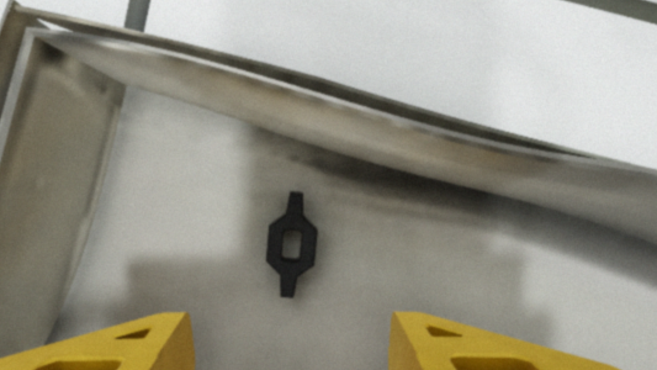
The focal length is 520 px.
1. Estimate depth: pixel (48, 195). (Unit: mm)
94 millimeters
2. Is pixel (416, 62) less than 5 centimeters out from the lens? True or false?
false
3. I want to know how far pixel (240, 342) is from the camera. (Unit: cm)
12.1 centimeters
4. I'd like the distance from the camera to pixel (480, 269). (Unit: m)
0.123 meters
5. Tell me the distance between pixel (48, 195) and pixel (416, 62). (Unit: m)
0.082 meters
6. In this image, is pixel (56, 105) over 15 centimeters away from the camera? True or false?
false
